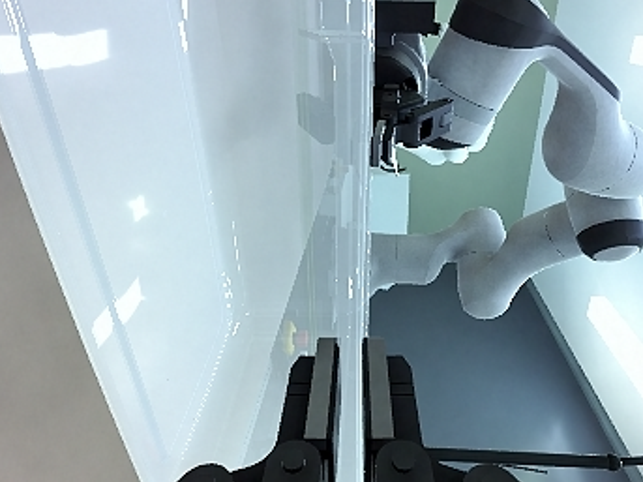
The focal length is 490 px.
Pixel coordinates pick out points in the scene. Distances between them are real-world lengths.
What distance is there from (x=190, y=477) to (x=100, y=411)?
11.8 centimetres

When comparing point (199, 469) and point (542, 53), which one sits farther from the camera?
point (542, 53)

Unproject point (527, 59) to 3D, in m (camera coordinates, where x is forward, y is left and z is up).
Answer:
(0.495, -0.216, 0.189)

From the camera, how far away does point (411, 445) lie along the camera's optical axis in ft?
0.357

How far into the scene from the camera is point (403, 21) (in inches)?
16.29

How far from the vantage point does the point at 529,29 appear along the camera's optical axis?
0.464 meters

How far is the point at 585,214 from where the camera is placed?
74.6 cm

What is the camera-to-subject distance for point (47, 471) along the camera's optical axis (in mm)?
174

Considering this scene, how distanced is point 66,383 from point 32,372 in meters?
0.020

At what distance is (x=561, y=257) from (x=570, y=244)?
41mm

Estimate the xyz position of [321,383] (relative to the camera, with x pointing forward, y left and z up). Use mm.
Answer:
(128, -1, -37)

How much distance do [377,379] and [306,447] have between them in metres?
0.027

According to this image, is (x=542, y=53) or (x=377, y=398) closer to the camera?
(x=377, y=398)

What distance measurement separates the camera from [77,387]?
0.190 metres

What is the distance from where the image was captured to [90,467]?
200 mm

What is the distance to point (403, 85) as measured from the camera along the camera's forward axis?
0.421 m

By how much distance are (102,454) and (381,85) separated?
338mm

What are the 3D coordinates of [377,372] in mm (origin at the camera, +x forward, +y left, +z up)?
(130, -16, -35)

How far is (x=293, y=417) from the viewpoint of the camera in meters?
0.124

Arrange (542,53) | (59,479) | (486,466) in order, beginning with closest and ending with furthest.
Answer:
(486,466) < (59,479) < (542,53)

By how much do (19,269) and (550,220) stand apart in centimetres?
89.6

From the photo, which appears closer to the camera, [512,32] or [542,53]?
[512,32]

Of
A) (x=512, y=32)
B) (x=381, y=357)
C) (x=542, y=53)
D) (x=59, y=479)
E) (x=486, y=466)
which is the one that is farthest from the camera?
(x=542, y=53)
